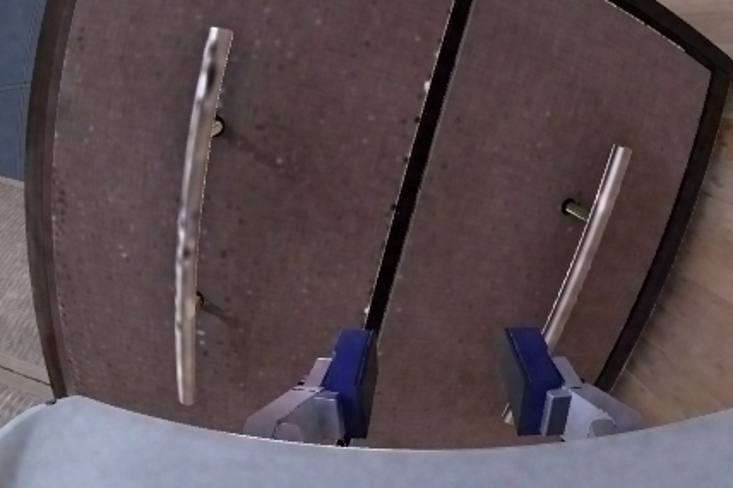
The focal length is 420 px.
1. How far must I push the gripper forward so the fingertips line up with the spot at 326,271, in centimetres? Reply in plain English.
The approach-axis offset between the TCP and the spot at 326,271 is 8.8 centimetres.
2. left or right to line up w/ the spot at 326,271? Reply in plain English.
To line up with the spot at 326,271, the gripper must shift left.
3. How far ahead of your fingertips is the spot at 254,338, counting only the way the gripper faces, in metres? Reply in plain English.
The along-axis distance from the fingertips to the spot at 254,338 works out to 0.080 metres.
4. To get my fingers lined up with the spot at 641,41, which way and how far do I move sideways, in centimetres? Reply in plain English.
Seen from the wrist camera, the spot at 641,41 is offset from the fingertips by 13.6 centimetres to the right.
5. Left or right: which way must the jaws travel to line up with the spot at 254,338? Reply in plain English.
With respect to the fingers, the spot at 254,338 is located on the left.
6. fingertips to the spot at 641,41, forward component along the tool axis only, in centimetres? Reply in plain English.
Ignoring sideways offset, the spot at 641,41 is ahead of the fingertips along the approach axis by 12.8 centimetres.
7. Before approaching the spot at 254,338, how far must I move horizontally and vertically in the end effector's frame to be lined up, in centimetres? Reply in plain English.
The in-plane displacement from the gripper axis to the spot at 254,338 amounts to 10.6 centimetres to the left and 4.5 centimetres down.
